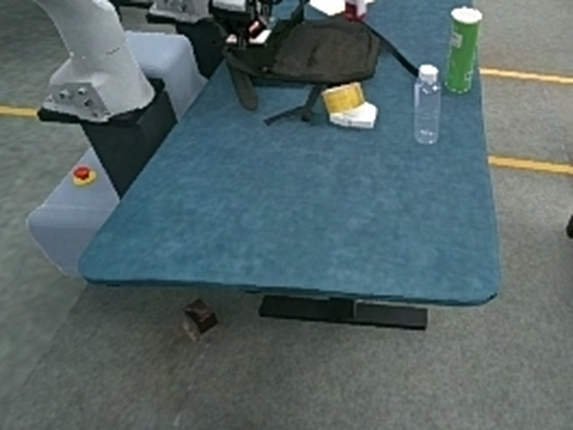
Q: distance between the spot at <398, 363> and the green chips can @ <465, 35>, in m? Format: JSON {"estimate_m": 1.02}
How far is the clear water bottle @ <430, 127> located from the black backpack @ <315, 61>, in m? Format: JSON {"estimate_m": 0.40}
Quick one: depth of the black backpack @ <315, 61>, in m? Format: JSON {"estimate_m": 1.19}
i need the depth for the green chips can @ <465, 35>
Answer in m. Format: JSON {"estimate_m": 0.98}
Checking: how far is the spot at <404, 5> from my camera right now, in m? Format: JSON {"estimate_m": 1.48}
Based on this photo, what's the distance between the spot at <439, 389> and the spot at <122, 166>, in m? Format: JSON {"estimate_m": 1.08}
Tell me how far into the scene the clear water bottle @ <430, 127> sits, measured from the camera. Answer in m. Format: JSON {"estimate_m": 0.95}
